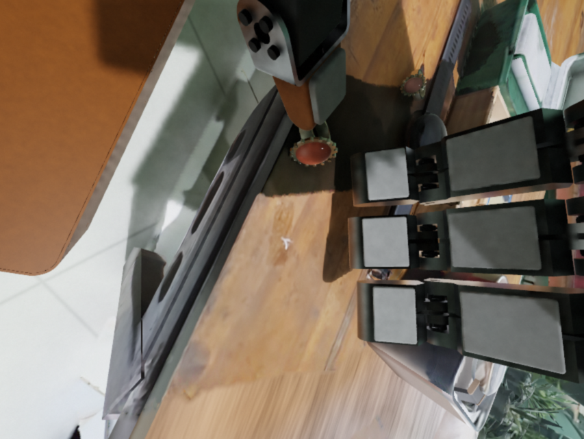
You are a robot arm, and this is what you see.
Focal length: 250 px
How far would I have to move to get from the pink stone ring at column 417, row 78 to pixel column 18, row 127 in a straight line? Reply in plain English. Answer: The real-world distance between the pink stone ring at column 417, row 78 and pixel column 18, row 127 is approximately 249 mm.
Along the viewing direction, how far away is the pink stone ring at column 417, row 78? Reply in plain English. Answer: The camera is separated from the pink stone ring at column 417, row 78 by 171 mm.
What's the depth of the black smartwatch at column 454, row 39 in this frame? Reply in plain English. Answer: The depth of the black smartwatch at column 454, row 39 is 207 mm.
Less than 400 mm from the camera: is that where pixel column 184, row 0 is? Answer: Yes
